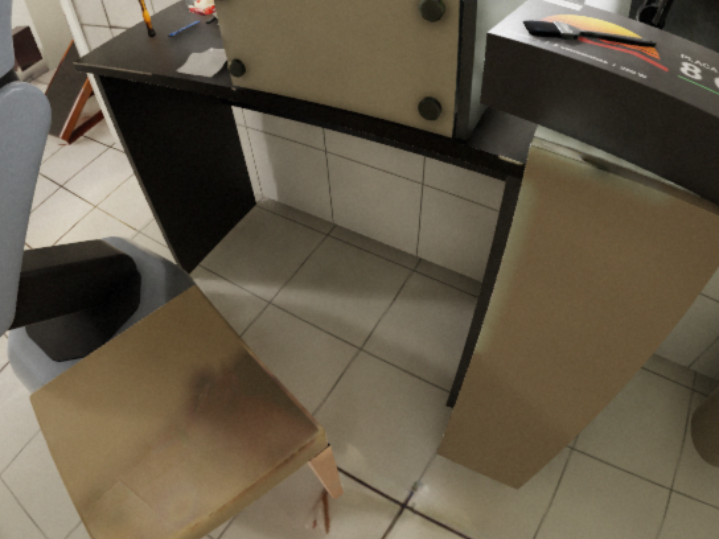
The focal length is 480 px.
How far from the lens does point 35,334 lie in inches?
37.82

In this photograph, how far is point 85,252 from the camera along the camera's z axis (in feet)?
3.191

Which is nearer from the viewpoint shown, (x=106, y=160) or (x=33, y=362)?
(x=33, y=362)

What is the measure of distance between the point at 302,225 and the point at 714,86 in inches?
53.02

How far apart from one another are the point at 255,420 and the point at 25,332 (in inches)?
28.72

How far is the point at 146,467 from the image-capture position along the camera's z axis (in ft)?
2.077

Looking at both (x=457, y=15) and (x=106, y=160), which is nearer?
(x=457, y=15)

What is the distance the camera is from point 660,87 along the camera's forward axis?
0.320 meters

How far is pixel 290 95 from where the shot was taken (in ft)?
2.126

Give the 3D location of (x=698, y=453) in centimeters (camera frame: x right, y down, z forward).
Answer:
(91.7, 49.7, 98.9)

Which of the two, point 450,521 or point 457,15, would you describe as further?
point 450,521

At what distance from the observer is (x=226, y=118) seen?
4.378 ft

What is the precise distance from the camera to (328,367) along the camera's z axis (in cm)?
123.1

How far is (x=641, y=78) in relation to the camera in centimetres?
32.8

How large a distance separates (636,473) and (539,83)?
41.44 inches

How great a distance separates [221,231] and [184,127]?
1.387 feet

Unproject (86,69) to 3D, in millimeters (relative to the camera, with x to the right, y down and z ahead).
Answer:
(-585, -434, 844)
